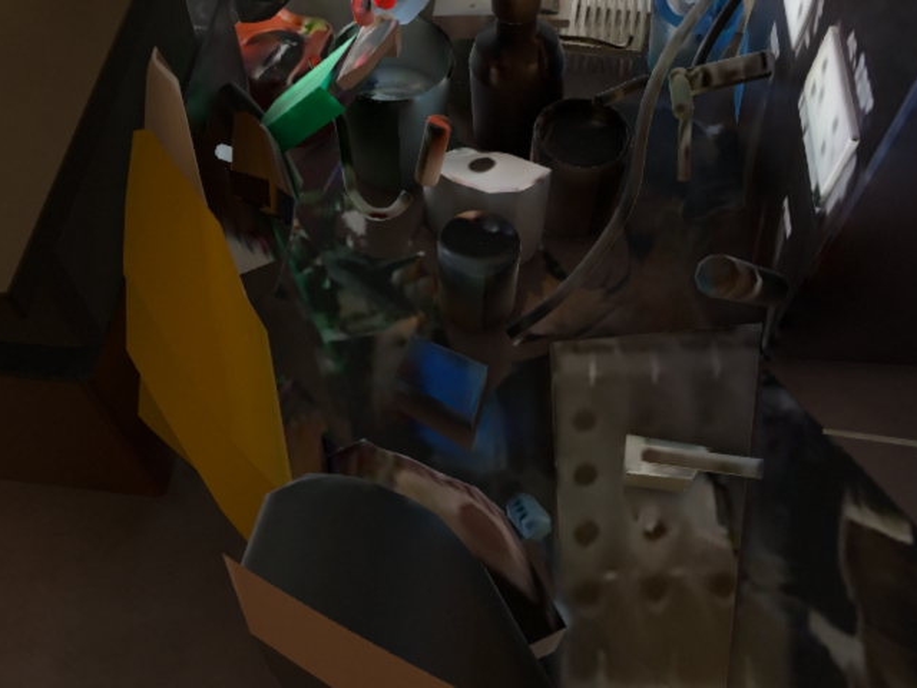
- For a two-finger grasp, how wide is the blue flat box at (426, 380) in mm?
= 37
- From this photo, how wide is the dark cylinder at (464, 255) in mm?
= 48
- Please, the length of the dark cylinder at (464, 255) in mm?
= 77
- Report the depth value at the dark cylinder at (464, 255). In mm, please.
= 566
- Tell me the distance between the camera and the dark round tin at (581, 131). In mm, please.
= 616
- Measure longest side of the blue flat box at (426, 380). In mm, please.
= 54
